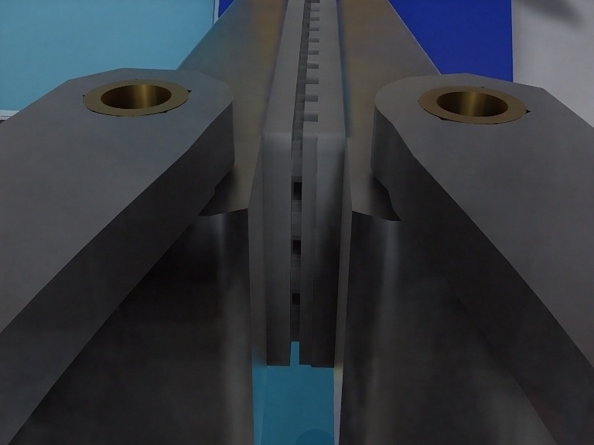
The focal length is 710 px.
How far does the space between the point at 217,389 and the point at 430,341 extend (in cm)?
1.4

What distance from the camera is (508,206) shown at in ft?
0.10

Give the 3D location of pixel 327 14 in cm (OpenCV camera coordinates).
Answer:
(0.3, -2.3, 8.0)

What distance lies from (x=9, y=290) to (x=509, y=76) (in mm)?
106

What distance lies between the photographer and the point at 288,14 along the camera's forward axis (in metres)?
0.08

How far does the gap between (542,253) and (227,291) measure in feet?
0.07

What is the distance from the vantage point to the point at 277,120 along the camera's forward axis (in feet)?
0.17

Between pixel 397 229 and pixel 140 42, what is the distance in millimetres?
96

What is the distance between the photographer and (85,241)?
0.03 meters

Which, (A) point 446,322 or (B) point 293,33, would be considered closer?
(A) point 446,322

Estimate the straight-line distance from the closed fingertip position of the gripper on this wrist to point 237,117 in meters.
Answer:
0.05

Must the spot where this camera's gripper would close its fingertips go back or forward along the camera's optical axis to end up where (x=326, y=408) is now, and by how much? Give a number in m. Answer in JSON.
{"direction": "forward", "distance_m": 0.019}

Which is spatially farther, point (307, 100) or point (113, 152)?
point (307, 100)

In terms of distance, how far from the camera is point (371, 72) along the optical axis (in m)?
0.06

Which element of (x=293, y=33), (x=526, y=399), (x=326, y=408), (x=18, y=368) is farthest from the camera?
(x=326, y=408)

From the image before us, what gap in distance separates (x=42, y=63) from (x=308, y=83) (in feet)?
0.26

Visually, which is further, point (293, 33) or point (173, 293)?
point (293, 33)

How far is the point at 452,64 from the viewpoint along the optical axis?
0.12 metres

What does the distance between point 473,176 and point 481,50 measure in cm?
9.2

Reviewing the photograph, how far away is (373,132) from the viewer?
0.135ft

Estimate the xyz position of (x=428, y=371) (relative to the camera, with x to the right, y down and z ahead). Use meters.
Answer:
(0.008, 0.009, 0.043)

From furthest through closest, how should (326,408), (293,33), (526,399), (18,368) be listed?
(326,408)
(293,33)
(526,399)
(18,368)

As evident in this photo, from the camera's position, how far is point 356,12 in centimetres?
7.7

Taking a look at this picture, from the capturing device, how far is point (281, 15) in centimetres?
7.7

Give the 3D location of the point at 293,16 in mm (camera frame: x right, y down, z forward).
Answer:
(0, -23, 79)

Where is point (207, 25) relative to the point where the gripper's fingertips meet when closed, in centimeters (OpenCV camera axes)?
(-1.7, -1.2, 2.3)
